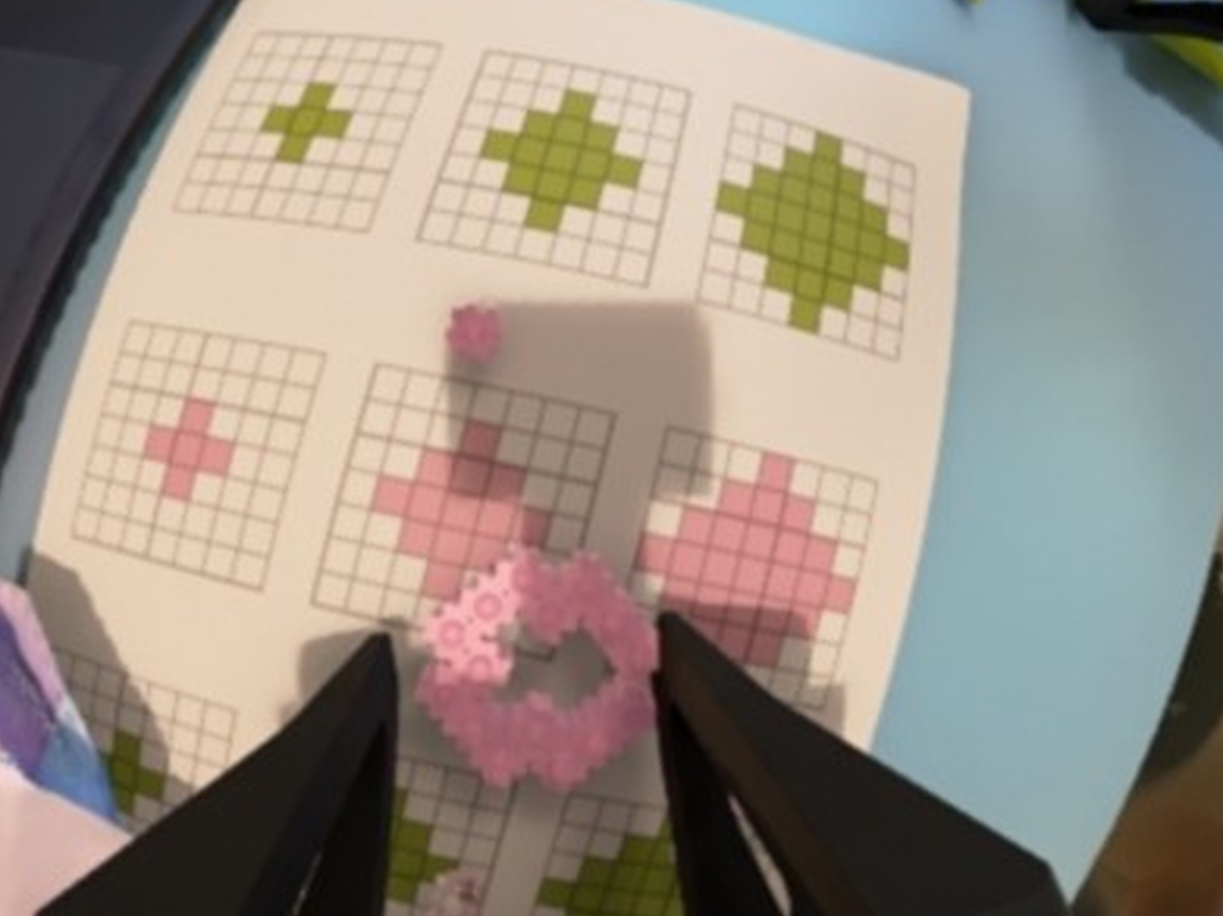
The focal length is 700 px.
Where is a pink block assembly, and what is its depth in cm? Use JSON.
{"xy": [500, 757], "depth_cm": 11.2}
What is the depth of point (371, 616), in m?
0.123
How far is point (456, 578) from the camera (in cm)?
12.3
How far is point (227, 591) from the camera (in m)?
0.123
